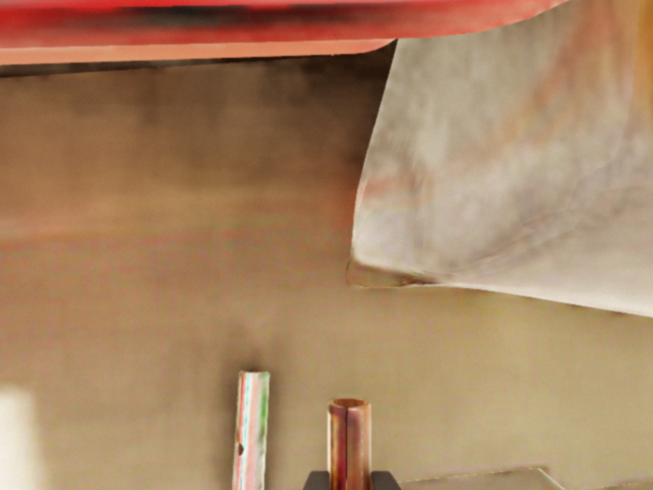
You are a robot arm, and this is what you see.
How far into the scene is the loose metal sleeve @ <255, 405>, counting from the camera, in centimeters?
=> About 15.7 centimeters.
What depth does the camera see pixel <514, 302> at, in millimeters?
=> About 185 millimeters.
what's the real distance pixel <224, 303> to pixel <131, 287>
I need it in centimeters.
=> About 3.0 centimeters.
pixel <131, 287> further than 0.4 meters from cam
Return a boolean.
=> False
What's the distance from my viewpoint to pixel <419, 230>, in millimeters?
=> About 142 millimeters.
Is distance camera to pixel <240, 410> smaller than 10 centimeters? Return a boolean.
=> False
